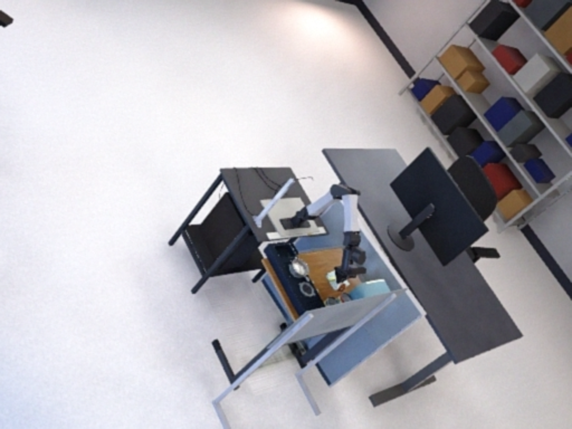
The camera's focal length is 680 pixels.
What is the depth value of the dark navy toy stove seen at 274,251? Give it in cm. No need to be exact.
333
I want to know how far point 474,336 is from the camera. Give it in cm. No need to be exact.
382
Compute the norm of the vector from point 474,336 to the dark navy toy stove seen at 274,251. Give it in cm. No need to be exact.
133
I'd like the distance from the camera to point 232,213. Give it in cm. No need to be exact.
371
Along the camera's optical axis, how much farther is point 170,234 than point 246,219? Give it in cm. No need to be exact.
59
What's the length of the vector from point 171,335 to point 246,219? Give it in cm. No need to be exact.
75
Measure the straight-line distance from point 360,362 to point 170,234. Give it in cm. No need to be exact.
134
